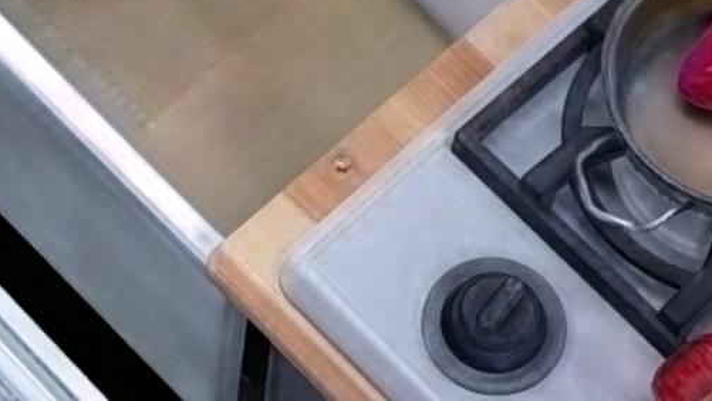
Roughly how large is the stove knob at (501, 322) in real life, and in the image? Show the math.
Physical span ≈ 3.6 cm
Endpoints: (440, 322), (546, 322)
Span in pixels = 546 - 440 = 106 px
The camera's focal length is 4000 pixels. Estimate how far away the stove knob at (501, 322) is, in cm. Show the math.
Depth = focal length × physical span / span in pixels = 4000 × 3.6 / 106 = 135.8 cm
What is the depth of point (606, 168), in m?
1.38
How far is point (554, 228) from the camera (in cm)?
135.7
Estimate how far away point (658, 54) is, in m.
1.38
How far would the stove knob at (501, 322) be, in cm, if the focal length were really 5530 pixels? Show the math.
Depth = focal length × physical span / span in pixels = 5530 × 3.6 / 106 = 187.8 cm
